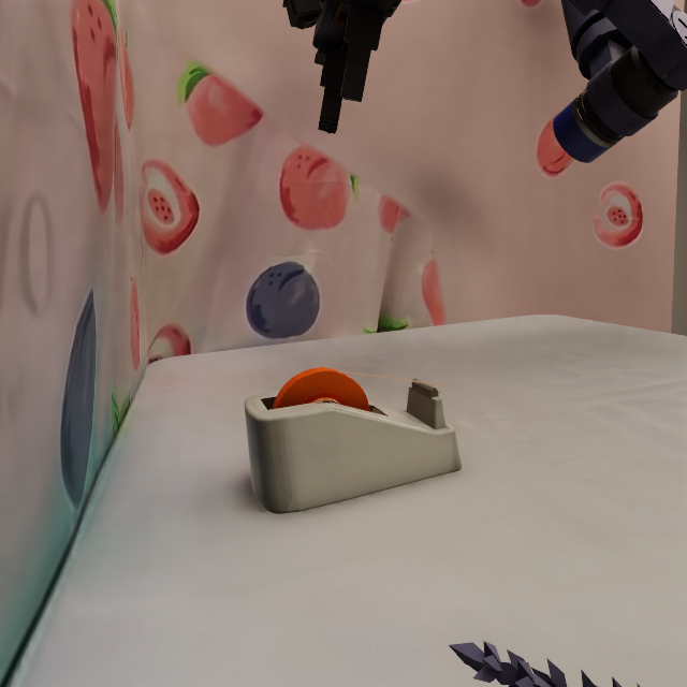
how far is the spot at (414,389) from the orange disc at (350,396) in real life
48 millimeters

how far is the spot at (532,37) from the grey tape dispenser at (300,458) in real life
814 millimeters

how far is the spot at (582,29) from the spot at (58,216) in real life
599 millimeters

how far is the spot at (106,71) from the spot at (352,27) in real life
177 millimeters

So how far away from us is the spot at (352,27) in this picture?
384 millimeters

